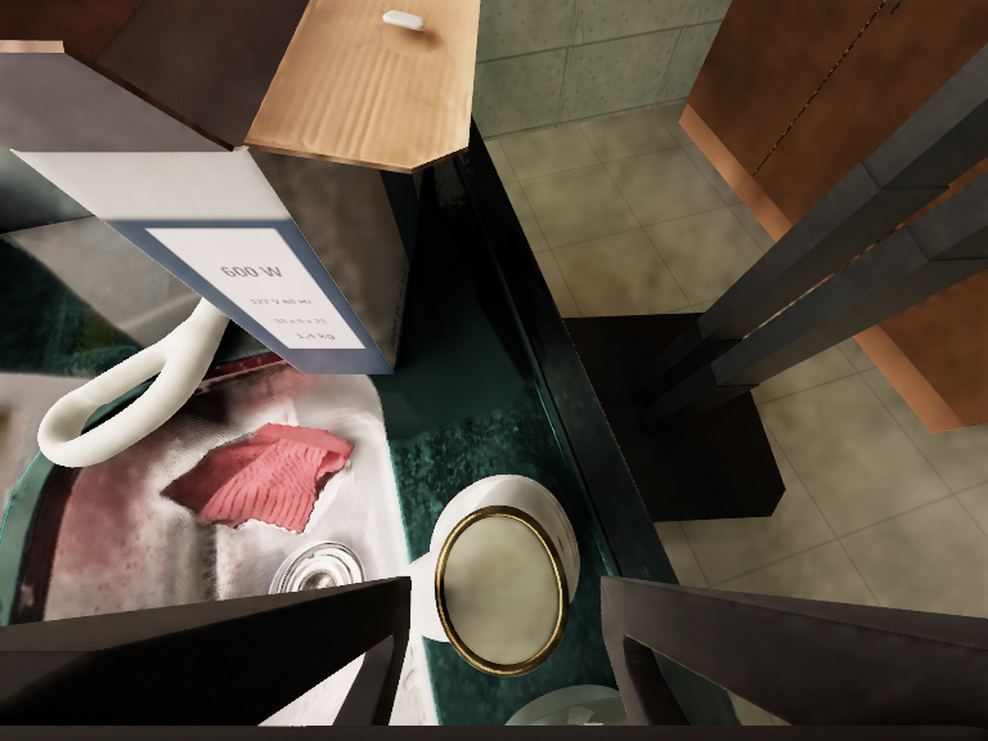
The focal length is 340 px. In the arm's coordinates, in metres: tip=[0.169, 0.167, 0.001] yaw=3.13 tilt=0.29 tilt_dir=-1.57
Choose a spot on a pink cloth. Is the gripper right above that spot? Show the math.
Pink cloth: pixel (293, 467)
Spot straight below the gripper: (505, 600)
Offset right in the picture ≈ -0.242 m
Offset up in the picture ≈ 0.072 m
Picture right, in the arm's axes = (cos(yaw), sin(yaw)) = (cos(3.13), sin(3.13)) = (-1.000, 0.012)
Picture up, in the arm's axes = (-sin(yaw), cos(yaw)) = (-0.012, -1.000)
Move = offset right · picture right + offset up · picture up = -0.242 · (-1.000, 0.012) + 0.072 · (-0.012, -1.000) = (0.241, -0.075) m
Goal = tip + move = (0.169, 0.167) + (0.241, -0.075) = (0.410, 0.092) m
Distance to move = √(0.241² + (-0.075)²) = 0.252 m
Lined up (within 0.02 m)? 0.252 ≥ 0.02, so no
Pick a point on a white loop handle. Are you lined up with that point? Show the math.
White loop handle: pixel (191, 353)
Spot straight below the gripper: (505, 600)
Offset right in the picture ≈ -0.266 m
Offset up in the picture ≈ 0.149 m
Picture right, in the arm's axes = (cos(yaw), sin(yaw)) = (cos(3.13), sin(3.13)) = (-1.000, 0.012)
Picture up, in the arm's axes = (-sin(yaw), cos(yaw)) = (-0.012, -1.000)
Move = offset right · picture right + offset up · picture up = -0.266 · (-1.000, 0.012) + 0.149 · (-0.012, -1.000) = (0.264, -0.152) m
Goal = tip + move = (0.169, 0.167) + (0.264, -0.152) = (0.433, 0.015) m
Distance to move = √(0.264² + (-0.152)²) = 0.305 m
Lined up (within 0.02 m)? 0.305 ≥ 0.02, so no
